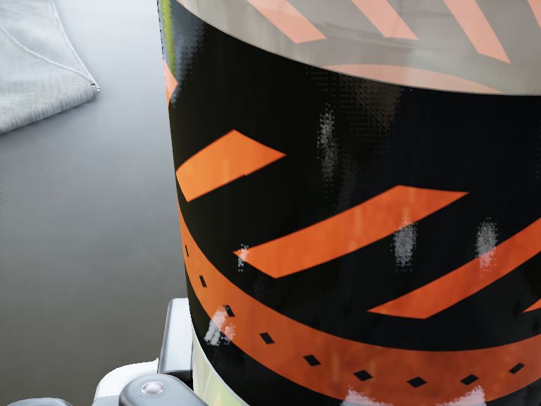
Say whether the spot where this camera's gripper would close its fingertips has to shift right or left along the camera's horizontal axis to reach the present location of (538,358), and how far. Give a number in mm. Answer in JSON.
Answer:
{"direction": "right", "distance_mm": 19}

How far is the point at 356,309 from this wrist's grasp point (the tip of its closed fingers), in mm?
92

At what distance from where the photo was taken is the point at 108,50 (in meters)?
0.497

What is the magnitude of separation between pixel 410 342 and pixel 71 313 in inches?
9.66

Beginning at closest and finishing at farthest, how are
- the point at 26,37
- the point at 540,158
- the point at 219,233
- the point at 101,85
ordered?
the point at 540,158, the point at 219,233, the point at 101,85, the point at 26,37

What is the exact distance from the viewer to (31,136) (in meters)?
0.404

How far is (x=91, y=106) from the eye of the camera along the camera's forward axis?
434 mm

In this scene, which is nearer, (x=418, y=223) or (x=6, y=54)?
(x=418, y=223)

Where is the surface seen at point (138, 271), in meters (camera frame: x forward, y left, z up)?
(0.317, 0.066, -0.034)

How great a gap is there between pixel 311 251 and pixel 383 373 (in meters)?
0.022

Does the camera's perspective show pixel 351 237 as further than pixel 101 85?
No

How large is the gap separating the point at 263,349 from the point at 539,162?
0.159ft

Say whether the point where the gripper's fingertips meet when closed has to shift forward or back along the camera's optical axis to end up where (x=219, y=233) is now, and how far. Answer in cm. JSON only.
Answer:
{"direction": "back", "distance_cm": 8.3}

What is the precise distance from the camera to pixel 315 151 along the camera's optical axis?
0.213 ft

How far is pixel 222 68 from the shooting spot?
0.067m

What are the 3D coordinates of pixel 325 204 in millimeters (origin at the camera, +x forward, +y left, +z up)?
(69, -6, 0)

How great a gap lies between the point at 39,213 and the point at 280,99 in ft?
1.027

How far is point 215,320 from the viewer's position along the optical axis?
10.0cm

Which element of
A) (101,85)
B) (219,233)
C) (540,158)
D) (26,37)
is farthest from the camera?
(26,37)

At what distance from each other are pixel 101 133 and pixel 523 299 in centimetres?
36.6

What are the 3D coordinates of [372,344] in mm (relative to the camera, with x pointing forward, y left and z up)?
(81, -13, -18)

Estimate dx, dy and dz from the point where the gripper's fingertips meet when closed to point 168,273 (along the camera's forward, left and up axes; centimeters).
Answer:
(15.0, 6.9, -0.6)

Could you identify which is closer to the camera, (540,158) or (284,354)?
(540,158)

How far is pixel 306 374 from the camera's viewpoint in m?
0.090

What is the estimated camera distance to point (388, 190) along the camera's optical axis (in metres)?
0.064

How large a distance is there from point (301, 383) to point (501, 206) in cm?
4.2

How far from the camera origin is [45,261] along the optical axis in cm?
32.0
